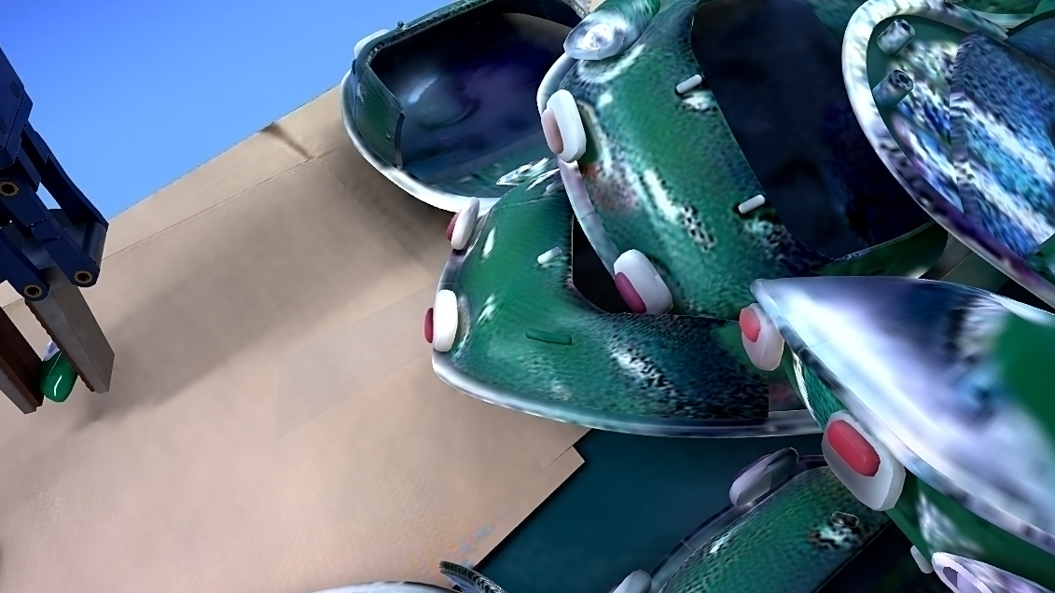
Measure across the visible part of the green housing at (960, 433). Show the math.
True size: about 6.9 cm
Edge pixels: (914, 559), (1011, 299)
Size in pixels = sqrt((1011 - 914)^2 + (559 - 299)^2) = 278 px
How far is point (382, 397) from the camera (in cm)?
40.6
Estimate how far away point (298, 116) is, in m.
0.580
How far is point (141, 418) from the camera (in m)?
0.422
